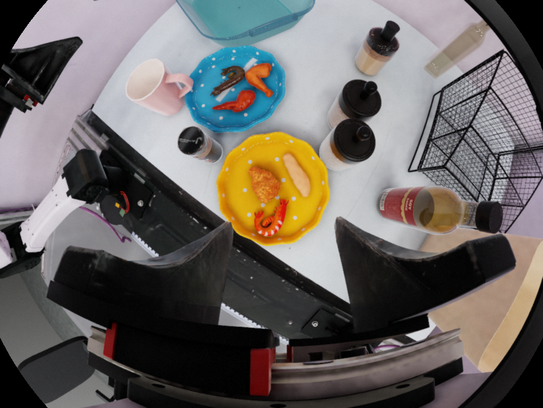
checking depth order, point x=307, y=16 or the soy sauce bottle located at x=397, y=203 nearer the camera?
soy sauce bottle located at x=397, y=203
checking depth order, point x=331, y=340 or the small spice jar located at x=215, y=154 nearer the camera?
point x=331, y=340
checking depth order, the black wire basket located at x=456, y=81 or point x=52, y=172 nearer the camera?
black wire basket located at x=456, y=81
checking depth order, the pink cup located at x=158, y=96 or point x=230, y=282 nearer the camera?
pink cup located at x=158, y=96
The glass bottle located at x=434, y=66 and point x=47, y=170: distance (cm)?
108.9
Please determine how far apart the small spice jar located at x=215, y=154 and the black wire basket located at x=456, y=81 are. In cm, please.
51.1
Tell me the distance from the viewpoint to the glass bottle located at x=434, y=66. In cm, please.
30.1
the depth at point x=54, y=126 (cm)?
32.6
